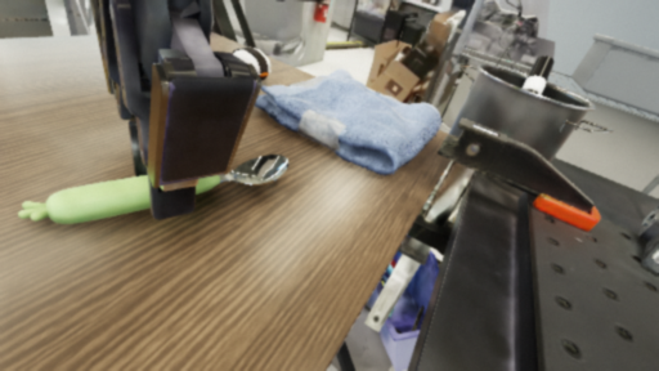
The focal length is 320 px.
1. Checking: how far is the blue towel at (x=376, y=147) from my camera right now? Give it in mm.
Roughly 274 millimeters
2. Looking at this photo, is point (x=147, y=65) or the green handled spoon at (x=58, y=210) farther from where the picture was taken?
The green handled spoon at (x=58, y=210)
3. What's the depth to point (x=407, y=137)? Give it in mm.
Roughly 305 millimeters
4. Pick the farther one: point (x=68, y=217) or point (x=252, y=153).
Point (x=252, y=153)
5. Kindly provide the distance between the green handled spoon at (x=58, y=210) and point (x=68, y=217). Give it in mm.
Roughly 5 millimeters
